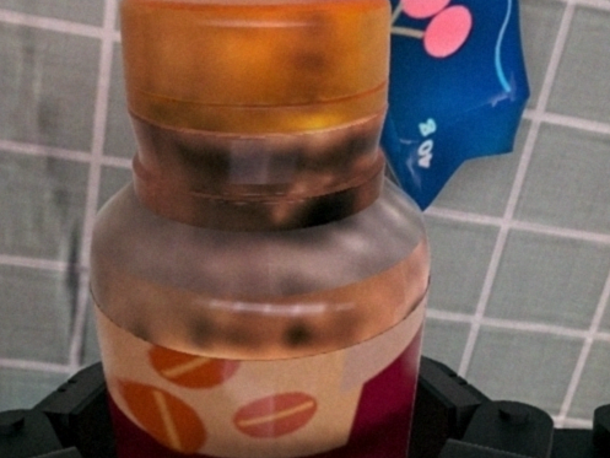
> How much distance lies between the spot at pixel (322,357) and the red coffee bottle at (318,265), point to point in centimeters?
1.2 centimetres
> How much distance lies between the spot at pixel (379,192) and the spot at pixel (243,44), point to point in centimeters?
3.2 centimetres
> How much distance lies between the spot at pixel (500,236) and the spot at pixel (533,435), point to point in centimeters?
14.2 centimetres
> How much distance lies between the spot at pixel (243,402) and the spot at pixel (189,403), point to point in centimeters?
0.8 centimetres
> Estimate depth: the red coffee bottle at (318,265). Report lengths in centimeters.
8.4 centimetres
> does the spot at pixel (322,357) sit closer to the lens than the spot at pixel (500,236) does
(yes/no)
yes
